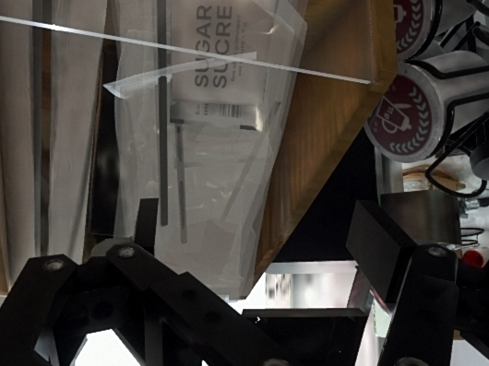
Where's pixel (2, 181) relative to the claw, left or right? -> Left, judging by the image.
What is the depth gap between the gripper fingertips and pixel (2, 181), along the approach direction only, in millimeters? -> Approximately 56mm.
